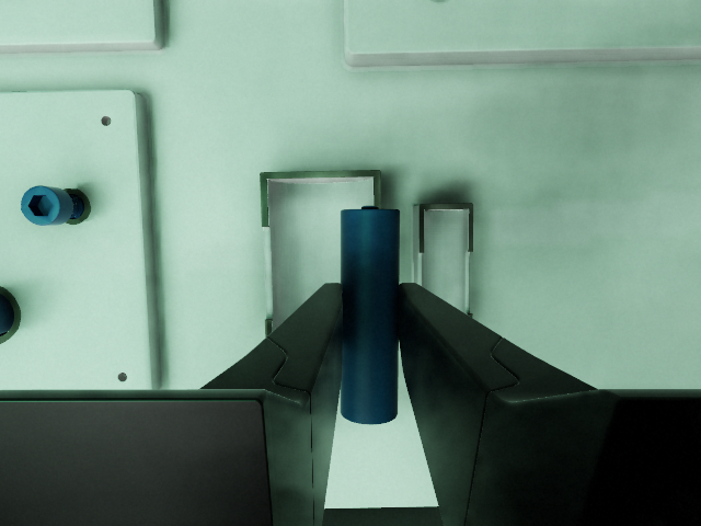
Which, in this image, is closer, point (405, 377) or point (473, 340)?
point (473, 340)

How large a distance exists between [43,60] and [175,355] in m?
0.116

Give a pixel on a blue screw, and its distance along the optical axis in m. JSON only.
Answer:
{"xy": [59, 210], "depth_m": 0.142}

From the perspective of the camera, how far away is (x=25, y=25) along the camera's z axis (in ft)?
0.504

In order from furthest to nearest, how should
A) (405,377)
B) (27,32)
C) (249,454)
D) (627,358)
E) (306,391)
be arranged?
1. (627,358)
2. (27,32)
3. (405,377)
4. (306,391)
5. (249,454)

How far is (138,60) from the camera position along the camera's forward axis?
0.165m

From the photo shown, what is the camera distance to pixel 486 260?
176 mm

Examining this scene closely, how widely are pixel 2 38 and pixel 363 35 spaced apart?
0.121 m

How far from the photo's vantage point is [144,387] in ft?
0.546

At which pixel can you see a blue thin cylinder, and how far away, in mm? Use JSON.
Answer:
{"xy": [362, 395], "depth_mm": 107}

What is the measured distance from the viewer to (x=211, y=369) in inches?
6.92

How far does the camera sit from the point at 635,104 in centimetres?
17.3

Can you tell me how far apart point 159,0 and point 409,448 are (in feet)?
0.611

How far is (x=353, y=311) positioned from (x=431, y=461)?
0.115 feet

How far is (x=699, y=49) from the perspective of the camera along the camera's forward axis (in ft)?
0.528

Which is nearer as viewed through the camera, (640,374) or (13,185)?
(13,185)

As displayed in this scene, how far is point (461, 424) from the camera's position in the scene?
0.071 meters

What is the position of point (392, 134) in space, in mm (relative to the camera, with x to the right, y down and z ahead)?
(15, -47, 170)

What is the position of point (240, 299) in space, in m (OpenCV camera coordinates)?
(-0.041, 0.014, 0.174)
